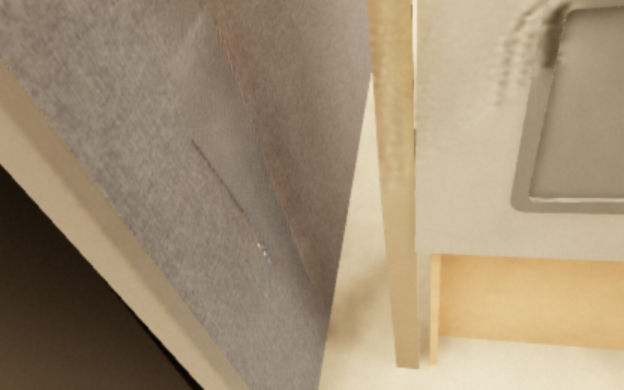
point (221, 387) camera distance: 16 in
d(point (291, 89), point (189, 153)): 10 in
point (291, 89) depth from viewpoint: 24 in
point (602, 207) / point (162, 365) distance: 16 in
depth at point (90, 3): 11 in
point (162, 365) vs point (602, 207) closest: point (602, 207)
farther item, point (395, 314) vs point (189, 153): point (395, 314)
